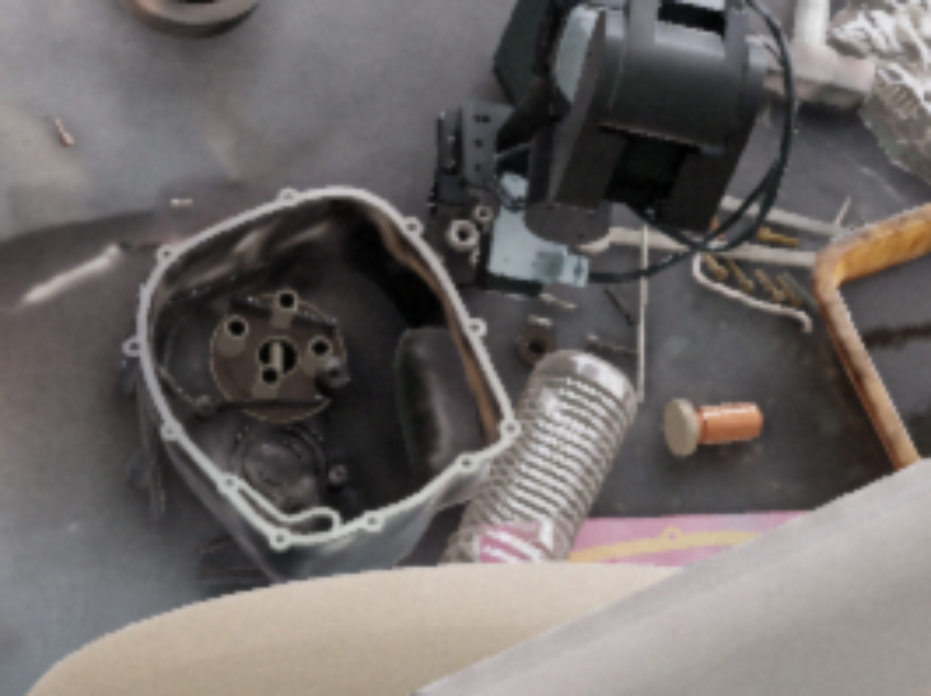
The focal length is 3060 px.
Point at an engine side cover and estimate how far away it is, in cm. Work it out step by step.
Position in the image: (400, 466)
Endpoints: (126, 474), (468, 318)
Span in pixels = sqrt((468 - 126)^2 + (474 - 318)^2) = 376 px
Real span ≈ 25.3 cm
Distance = focal length * real span / span in pixels = 3060 * 25.3 / 376 = 205.9 cm
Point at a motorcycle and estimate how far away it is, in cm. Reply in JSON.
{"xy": [852, 662], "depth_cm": 146.0}
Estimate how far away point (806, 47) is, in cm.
230.1
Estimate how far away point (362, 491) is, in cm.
209.5
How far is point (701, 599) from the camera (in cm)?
141.7
